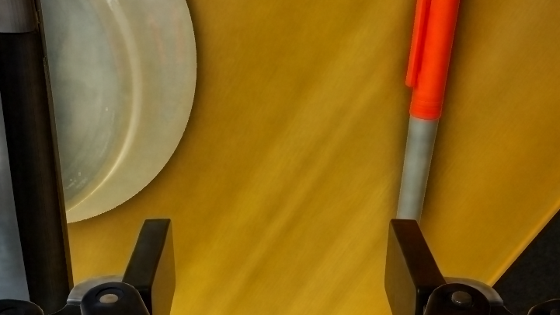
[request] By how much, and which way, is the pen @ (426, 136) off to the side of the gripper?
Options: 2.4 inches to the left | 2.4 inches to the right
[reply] 2.4 inches to the right
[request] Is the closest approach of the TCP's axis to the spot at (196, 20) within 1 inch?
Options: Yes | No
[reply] No
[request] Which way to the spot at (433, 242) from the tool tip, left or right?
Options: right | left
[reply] right
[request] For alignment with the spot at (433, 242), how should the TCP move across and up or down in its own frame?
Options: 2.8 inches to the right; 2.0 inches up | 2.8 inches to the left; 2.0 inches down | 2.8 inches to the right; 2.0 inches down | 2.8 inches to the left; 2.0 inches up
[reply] 2.8 inches to the right; 2.0 inches down
